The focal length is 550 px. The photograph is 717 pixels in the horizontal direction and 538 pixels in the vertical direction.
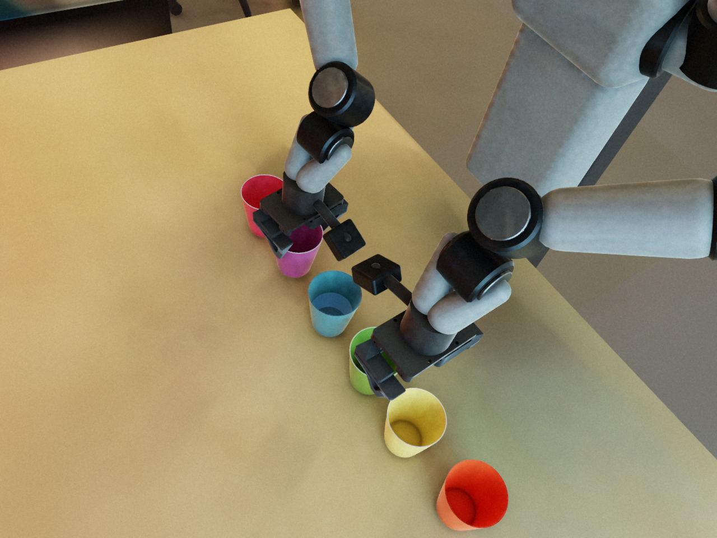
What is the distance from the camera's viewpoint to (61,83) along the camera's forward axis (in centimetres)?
107.9

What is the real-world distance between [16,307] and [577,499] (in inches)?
33.04

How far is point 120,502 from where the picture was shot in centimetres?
67.1

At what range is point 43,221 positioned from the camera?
88.9 centimetres

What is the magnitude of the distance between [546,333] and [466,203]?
29.4cm

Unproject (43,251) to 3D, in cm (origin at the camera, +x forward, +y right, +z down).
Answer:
(85.6, -49.1, -2.7)

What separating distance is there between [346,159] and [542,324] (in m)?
0.461

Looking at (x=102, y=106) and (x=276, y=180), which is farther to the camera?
(x=102, y=106)

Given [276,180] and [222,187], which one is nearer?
[276,180]

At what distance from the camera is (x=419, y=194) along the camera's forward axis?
1049 millimetres

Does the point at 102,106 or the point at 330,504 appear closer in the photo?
the point at 330,504

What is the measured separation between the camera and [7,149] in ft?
3.161

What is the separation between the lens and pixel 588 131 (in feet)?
2.353

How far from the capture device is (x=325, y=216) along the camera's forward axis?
72.4cm

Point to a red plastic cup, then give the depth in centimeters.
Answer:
(482, 489), 71.1 centimeters

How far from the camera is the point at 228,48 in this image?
1.222 m

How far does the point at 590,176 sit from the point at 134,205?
30.84 inches

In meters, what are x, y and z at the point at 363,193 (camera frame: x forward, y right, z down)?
(1.029, 0.010, -0.142)

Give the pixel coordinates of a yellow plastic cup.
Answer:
(409, 411)
